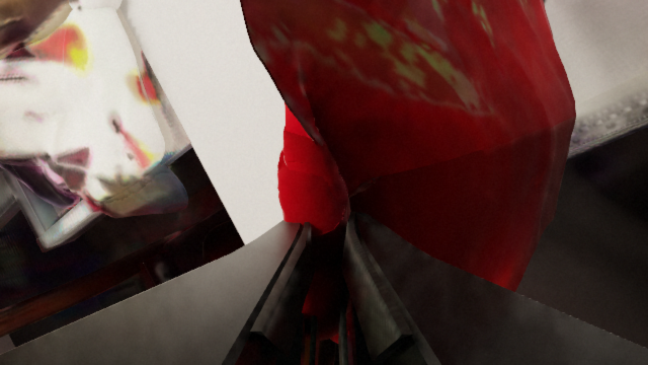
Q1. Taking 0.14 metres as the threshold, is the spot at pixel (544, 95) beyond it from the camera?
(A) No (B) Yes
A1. B

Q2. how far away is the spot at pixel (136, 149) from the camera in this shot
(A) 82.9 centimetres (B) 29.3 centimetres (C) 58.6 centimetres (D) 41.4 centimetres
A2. C

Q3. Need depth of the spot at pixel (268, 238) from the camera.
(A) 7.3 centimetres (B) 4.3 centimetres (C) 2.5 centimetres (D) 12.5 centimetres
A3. A

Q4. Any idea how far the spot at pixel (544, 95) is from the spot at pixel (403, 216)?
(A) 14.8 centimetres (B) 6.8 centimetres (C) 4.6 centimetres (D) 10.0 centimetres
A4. A

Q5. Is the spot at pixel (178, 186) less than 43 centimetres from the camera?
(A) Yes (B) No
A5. B

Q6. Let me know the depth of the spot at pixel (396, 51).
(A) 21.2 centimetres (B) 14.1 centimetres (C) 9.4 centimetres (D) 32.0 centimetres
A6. B

